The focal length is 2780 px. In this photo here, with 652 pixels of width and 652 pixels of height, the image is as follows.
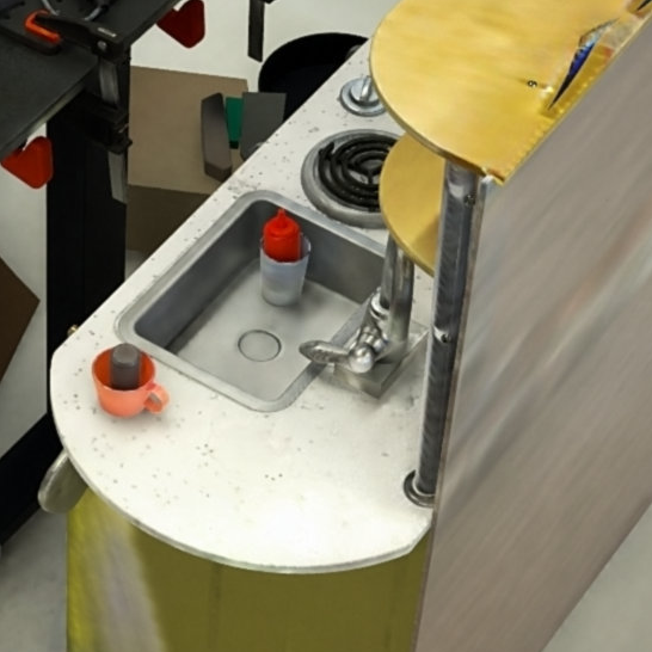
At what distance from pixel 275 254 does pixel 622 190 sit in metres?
0.358

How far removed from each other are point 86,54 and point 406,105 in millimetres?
525

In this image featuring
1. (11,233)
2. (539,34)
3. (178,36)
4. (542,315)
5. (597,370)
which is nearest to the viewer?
(539,34)

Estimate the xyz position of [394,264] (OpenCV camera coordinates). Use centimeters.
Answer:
(5.9, -5.3, 239.1)

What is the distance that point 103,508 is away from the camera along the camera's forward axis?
106.97 inches

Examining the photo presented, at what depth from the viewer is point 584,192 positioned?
2377 millimetres

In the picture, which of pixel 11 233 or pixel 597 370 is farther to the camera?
pixel 11 233

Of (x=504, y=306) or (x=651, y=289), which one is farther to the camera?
(x=651, y=289)

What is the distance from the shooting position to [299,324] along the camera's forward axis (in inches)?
105.53

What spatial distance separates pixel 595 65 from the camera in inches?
87.84

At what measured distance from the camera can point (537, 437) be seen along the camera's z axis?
8.575ft

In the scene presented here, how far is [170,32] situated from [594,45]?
768 millimetres

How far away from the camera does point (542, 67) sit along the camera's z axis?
7.297ft

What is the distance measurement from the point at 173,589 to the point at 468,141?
751 mm

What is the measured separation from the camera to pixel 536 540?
9.171 ft

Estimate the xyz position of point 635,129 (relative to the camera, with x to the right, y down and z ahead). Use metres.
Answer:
(0.271, -0.172, 2.431)

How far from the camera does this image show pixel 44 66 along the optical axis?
2595 mm

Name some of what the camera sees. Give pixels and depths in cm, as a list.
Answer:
- cup (285, 283): 266.6 cm
- faucet (399, 289): 238.6 cm
- orange container (134, 399): 247.1 cm
- tap lever (356, 360): 249.7 cm
